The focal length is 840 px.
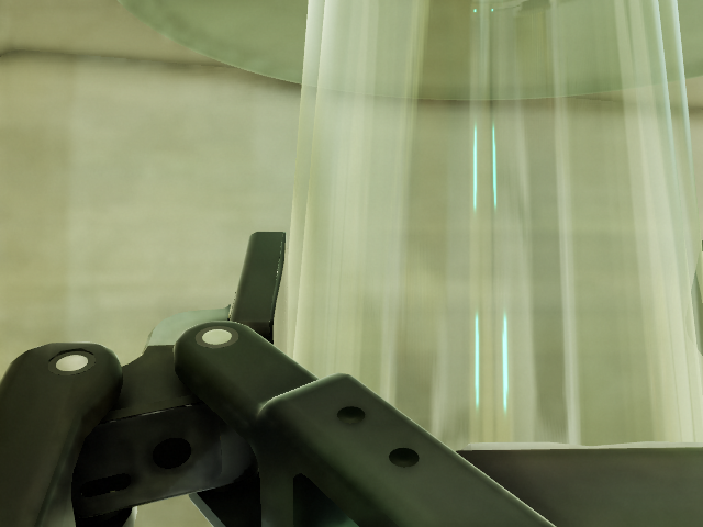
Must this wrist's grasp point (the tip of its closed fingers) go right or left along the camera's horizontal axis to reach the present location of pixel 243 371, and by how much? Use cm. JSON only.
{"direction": "left", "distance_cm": 4.1}

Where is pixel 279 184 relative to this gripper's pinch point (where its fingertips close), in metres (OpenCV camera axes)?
(-0.056, -0.030, 0.168)

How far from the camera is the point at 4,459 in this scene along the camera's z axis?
0.091m

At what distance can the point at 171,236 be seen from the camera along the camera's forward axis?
1.077ft

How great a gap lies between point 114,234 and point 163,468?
8.75 inches

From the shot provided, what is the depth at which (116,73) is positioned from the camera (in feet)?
1.074

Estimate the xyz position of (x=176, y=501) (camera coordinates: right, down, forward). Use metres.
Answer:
(-0.067, 0.091, 0.322)

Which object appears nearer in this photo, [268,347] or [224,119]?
[268,347]

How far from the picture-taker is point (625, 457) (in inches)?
3.83

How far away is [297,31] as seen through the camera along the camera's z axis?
0.284 metres

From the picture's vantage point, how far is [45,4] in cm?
27.4

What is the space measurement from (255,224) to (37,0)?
0.114 metres

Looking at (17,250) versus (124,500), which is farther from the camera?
(17,250)

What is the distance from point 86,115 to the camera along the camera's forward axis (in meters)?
0.323

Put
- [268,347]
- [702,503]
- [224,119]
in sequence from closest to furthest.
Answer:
[702,503]
[268,347]
[224,119]

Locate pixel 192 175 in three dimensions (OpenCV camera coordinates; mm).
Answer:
(-62, -35, 332)

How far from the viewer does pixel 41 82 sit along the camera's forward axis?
12.60 inches

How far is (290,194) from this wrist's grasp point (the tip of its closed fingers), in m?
0.179

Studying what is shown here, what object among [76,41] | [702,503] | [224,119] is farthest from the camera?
[224,119]

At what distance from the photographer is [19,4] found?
274 mm

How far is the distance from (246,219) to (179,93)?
56 mm

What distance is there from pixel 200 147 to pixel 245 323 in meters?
0.221

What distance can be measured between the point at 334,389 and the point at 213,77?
26.1 centimetres

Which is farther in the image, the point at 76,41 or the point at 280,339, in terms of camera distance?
the point at 76,41

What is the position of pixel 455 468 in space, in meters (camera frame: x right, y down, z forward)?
(0.010, 0.020, 0.084)

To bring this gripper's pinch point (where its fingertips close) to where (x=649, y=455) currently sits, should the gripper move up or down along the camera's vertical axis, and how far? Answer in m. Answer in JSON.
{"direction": "down", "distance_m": 0.023}

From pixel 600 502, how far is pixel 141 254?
0.260m
